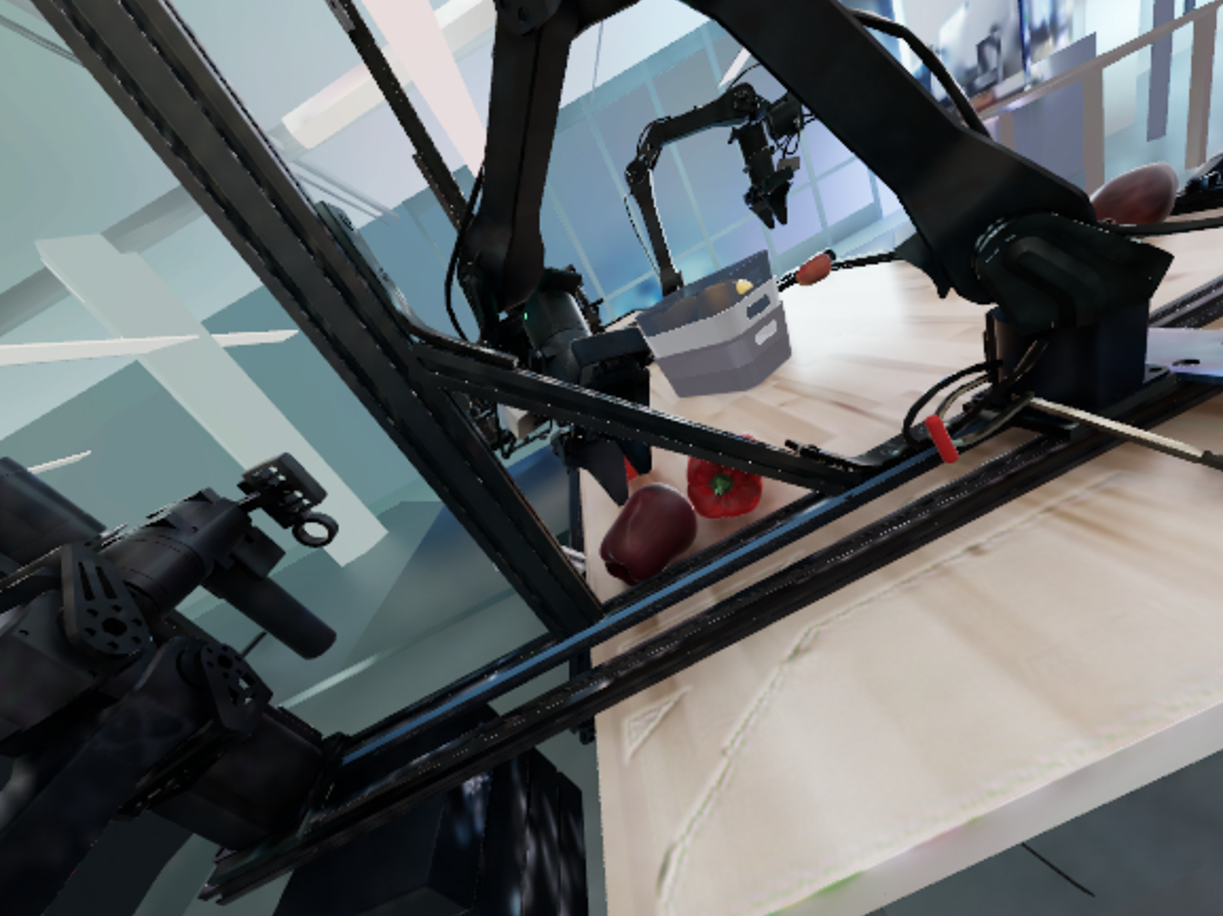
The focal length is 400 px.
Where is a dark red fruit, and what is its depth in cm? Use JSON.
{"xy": [650, 527], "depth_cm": 30.6}
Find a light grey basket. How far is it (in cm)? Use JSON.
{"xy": [682, 339], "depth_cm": 60.6}
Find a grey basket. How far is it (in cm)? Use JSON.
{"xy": [690, 299], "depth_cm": 54.6}
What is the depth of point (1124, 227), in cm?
20.9
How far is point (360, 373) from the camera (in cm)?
21.5
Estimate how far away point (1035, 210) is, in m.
0.19
